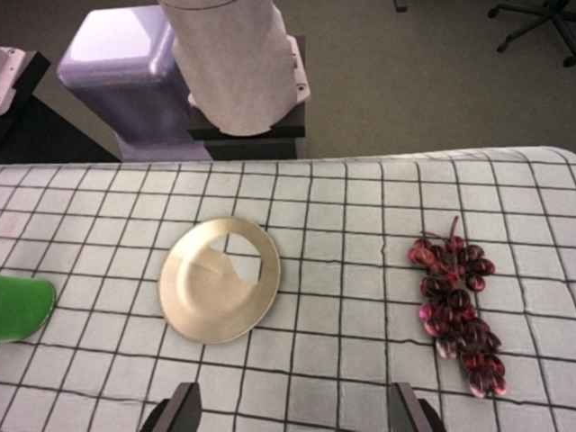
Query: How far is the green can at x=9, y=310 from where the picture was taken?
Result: 9.7 in
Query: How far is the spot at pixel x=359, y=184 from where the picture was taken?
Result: 11.5 in
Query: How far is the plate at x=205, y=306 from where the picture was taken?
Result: 10.2 in
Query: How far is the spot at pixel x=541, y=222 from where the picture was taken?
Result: 9.6 in
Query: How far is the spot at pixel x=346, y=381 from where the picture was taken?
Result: 8.5 in
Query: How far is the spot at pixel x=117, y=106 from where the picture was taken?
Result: 18.3 in
